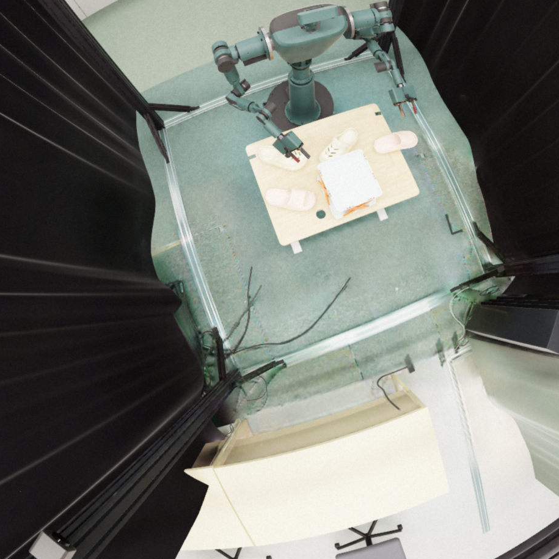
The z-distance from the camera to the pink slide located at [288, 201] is 161 cm.
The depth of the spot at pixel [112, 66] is 152 cm.
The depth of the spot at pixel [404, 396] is 178 cm.
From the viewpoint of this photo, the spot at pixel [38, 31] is 113 cm away.
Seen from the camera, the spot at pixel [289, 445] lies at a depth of 169 cm.
